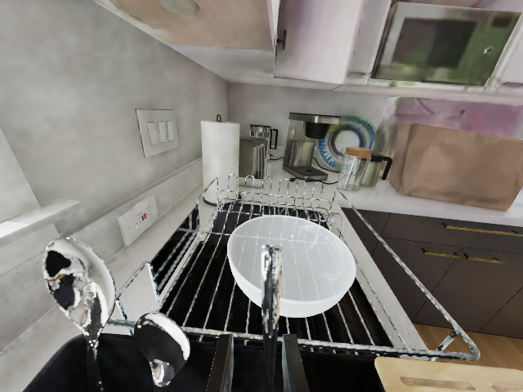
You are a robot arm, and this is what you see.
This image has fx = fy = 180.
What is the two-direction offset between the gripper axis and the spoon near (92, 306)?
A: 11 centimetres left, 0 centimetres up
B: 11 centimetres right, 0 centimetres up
A
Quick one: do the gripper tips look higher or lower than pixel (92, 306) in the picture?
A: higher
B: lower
B
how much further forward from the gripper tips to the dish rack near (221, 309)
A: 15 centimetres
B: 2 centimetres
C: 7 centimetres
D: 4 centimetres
A
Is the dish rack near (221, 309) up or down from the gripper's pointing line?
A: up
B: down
B
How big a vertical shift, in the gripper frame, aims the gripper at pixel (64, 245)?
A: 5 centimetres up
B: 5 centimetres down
A
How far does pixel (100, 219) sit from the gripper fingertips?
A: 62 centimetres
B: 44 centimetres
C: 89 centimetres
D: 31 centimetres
B
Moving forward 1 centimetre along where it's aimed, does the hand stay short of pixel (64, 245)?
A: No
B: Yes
B
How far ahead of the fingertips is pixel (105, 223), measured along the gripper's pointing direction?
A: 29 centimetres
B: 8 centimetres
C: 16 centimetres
A
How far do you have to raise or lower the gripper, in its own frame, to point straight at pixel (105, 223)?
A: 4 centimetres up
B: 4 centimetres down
B
